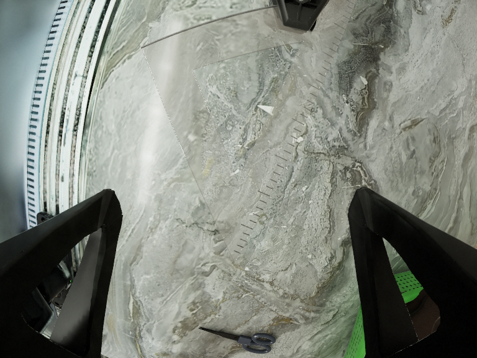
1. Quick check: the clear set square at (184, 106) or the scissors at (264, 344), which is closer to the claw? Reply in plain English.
The nearer one: the clear set square.
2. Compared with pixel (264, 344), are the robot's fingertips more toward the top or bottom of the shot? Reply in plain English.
The robot's fingertips are closer to the top edge than pixel (264, 344).
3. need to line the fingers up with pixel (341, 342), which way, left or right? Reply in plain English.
My answer: right.
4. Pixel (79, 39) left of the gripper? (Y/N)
Y.
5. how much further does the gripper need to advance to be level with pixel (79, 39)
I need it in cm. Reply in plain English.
About 26.5 centimeters along the axis.
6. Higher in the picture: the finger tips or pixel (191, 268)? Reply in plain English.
The finger tips are higher in the picture.
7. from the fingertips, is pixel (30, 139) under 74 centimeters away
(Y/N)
Y.
